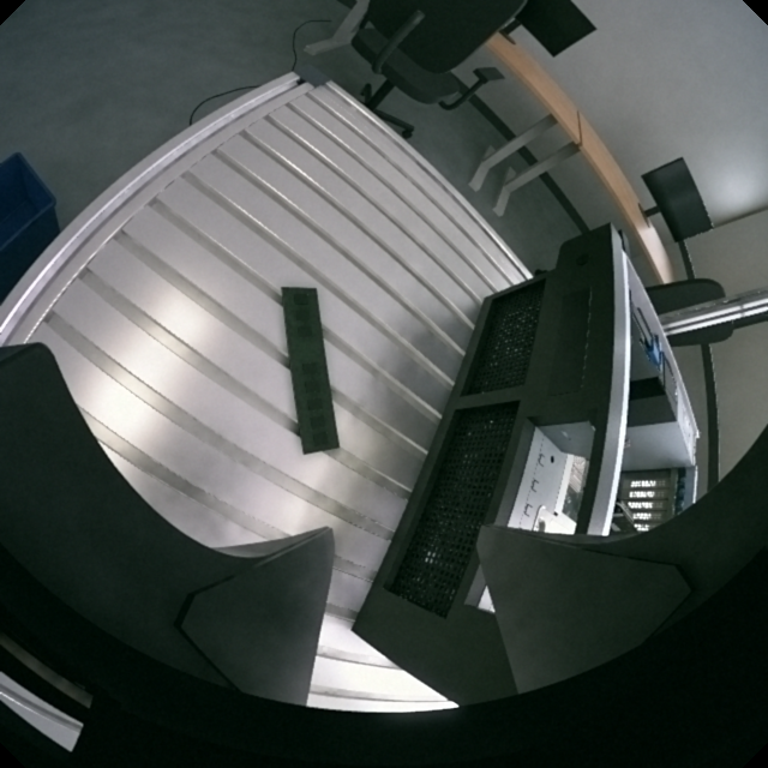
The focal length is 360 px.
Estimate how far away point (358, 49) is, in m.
1.000
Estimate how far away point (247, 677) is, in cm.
3.9
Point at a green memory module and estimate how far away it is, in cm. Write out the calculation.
Position in the image: (312, 420)
Endpoints: (297, 286), (321, 451)
Size in pixels = √((321 − 297)² + (451 − 286)²) = 167 px
Actual size ≈ 13.3 cm
Distance = focal length × actual size ÷ size in pixels = 360 × 13.3 ÷ 167 = 28.7 cm
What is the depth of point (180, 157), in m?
0.247
